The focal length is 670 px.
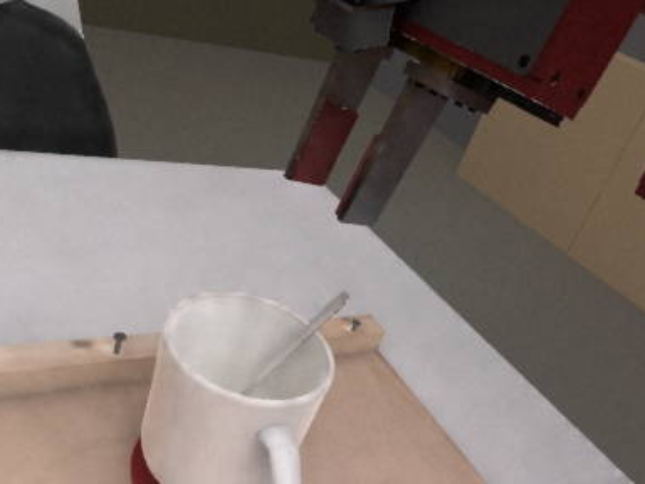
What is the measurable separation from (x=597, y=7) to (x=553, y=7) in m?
0.015

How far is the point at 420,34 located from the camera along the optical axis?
0.885 feet

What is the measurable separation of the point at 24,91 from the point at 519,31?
0.891m

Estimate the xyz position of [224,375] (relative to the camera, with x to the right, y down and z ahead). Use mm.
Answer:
(-58, 80, 398)

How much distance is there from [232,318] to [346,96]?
5.59 inches

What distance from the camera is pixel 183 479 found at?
330 millimetres

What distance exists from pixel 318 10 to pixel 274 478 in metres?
0.203

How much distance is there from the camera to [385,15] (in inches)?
10.46

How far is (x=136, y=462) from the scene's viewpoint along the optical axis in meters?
0.365

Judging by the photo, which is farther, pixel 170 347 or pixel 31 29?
pixel 31 29

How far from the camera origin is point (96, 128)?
102.6 centimetres

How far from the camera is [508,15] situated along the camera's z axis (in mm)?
245

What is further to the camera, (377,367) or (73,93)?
(73,93)

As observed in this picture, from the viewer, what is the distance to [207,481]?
32.8 cm

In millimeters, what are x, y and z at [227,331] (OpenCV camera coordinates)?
(-54, 52, 383)

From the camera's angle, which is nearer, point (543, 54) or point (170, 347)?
point (543, 54)

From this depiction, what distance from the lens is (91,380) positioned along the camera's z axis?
406mm
